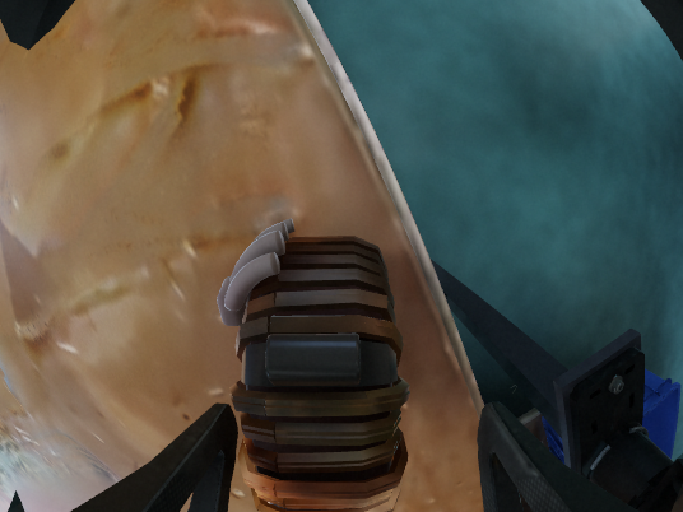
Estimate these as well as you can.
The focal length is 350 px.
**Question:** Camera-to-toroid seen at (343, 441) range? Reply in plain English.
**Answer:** The toroid seen at (343, 441) appears at a camera distance of 73 millimetres.

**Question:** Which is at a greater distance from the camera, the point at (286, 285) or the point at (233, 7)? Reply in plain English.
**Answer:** As for the point at (286, 285) and the point at (233, 7), the farther away is the point at (233, 7).

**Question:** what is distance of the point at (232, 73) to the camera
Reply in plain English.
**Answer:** The point at (232, 73) has a depth from the camera of 163 millimetres.

